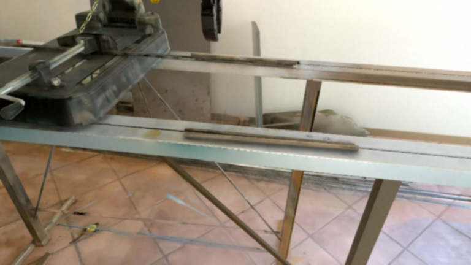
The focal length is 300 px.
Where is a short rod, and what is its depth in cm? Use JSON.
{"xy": [196, 135], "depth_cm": 48.6}
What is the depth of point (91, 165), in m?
1.85
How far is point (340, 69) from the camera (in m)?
0.73
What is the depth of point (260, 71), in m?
0.75
